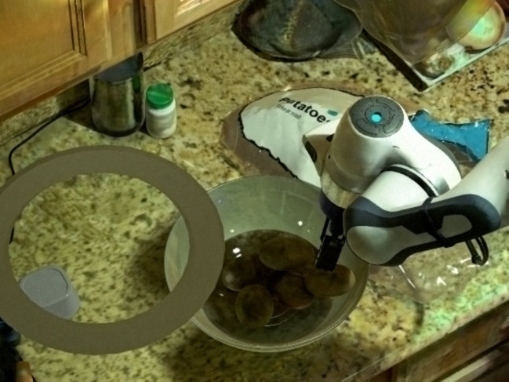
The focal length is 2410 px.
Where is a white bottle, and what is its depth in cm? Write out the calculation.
Position in the image: (167, 120)
Opposite edges: (146, 118), (176, 117)
Size in pixels = sqrt((176 - 146)**2 + (118 - 117)**2) = 30 px
Physical size ~ 4.6 cm
Distance = focal length * physical size / size in pixels = 2410 * 4.6 / 30 = 369.5 cm
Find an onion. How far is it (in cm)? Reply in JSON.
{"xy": [493, 19], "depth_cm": 371.2}
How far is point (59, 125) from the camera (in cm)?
371.3
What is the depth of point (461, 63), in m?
3.730
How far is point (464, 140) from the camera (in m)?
3.666
